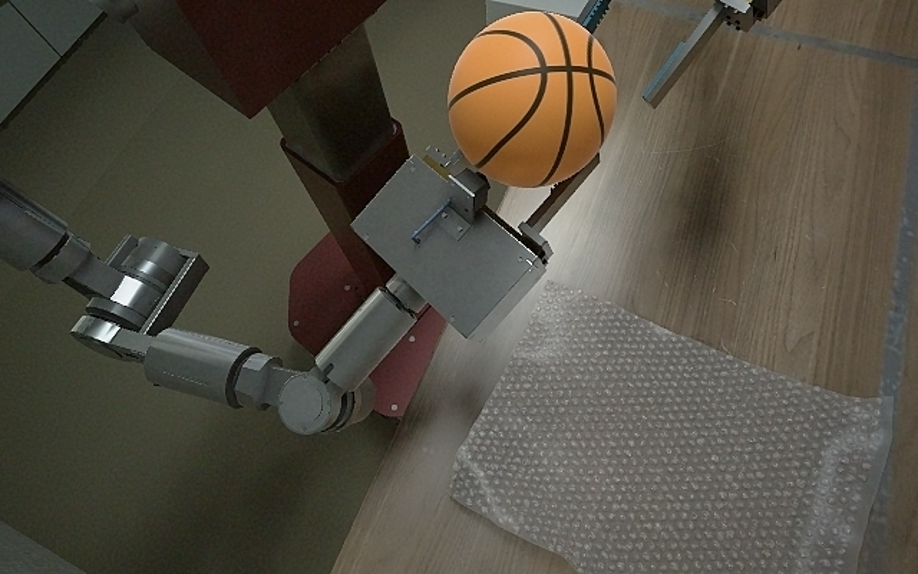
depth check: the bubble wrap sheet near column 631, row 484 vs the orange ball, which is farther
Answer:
the bubble wrap sheet
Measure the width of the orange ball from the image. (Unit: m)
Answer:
approximately 0.114 m
